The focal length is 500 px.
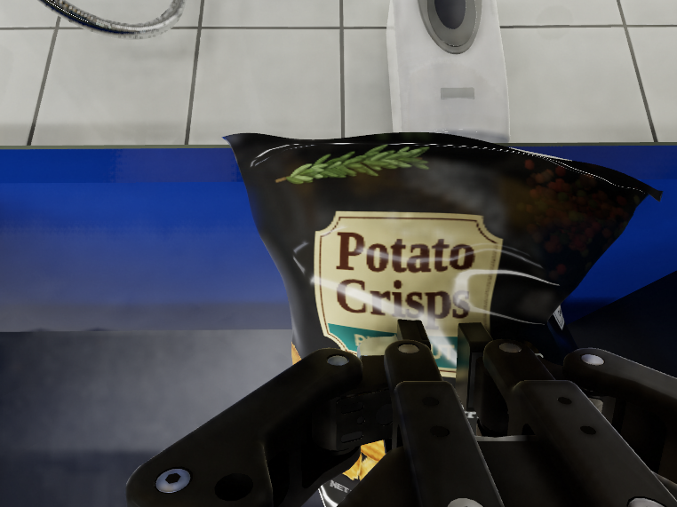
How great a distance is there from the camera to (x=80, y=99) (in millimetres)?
665

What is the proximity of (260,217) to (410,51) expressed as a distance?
19.14 inches

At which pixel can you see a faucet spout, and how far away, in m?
(124,29), 0.555 m

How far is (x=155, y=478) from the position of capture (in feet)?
0.263

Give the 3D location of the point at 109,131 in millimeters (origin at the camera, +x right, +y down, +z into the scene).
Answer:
(-297, -158, 647)

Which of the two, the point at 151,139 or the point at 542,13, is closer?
the point at 151,139

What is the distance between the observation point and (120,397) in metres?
0.513

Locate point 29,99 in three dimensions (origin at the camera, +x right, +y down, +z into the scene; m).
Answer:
(-0.412, -0.206, 0.665)

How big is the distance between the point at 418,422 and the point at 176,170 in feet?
0.596

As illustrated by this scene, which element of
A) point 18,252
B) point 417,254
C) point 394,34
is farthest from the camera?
point 394,34

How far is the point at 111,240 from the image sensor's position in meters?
0.294

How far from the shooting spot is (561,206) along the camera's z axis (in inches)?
5.52

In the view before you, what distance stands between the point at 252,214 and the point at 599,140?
611 mm

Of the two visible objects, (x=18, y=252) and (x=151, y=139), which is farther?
(x=151, y=139)

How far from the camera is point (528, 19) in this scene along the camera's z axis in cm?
71.3

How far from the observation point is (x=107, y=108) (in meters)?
0.659

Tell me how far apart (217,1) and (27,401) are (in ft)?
1.903

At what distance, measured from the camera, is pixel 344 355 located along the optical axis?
120 millimetres
